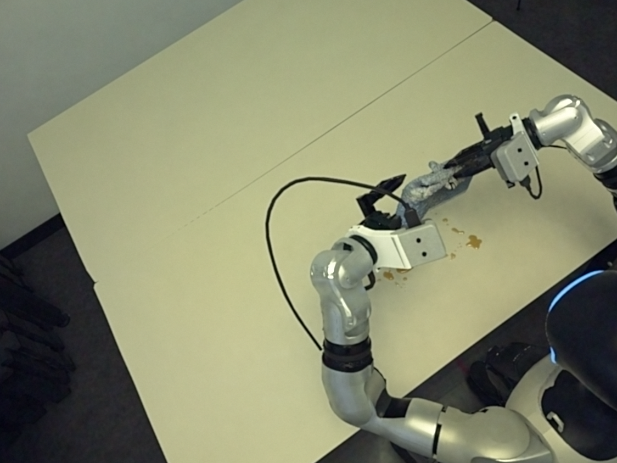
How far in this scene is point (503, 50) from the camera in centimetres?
126.2

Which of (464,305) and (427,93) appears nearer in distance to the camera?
(464,305)

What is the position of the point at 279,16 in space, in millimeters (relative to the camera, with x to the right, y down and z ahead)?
(-85, -635, 1489)

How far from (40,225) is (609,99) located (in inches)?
84.57

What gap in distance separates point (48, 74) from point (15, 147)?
0.32 meters

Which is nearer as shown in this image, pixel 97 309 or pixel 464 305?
pixel 464 305

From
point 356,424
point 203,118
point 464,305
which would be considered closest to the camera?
point 356,424

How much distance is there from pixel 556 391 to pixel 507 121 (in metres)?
0.72

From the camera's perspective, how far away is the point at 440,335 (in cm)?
97.2

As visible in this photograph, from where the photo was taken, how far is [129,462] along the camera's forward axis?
1746 millimetres

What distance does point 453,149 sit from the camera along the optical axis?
1.16 metres

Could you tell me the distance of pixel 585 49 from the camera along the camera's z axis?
216.4cm

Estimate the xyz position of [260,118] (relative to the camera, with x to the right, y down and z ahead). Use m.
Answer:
(-0.125, -0.293, 1.317)

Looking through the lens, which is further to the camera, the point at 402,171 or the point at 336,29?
the point at 336,29

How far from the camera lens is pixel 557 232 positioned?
1.02 m

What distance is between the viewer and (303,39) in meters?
1.42

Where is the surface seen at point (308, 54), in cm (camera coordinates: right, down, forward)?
(-0.1, -48.8, 139.3)

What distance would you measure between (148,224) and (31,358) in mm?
905

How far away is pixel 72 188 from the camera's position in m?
1.34

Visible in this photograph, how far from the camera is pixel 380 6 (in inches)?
55.99

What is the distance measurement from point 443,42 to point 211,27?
0.69 m

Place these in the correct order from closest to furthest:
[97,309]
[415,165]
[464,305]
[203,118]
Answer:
[464,305], [415,165], [203,118], [97,309]

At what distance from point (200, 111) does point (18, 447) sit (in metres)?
1.42
